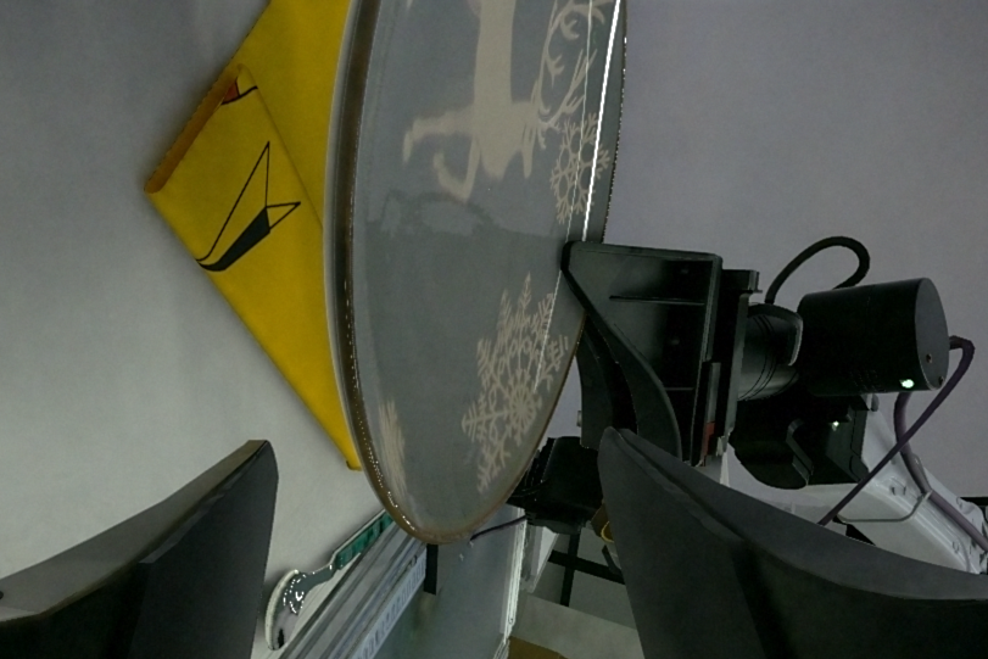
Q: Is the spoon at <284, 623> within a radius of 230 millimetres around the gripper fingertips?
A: Nope
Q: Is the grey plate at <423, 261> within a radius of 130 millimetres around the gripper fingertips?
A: Yep
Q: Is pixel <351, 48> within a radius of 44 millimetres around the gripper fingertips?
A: Nope
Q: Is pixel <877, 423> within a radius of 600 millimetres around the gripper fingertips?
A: Yep
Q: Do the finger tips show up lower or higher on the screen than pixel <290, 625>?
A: Higher
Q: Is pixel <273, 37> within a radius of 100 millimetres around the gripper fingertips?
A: Nope
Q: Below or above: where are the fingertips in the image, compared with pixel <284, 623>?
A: Above
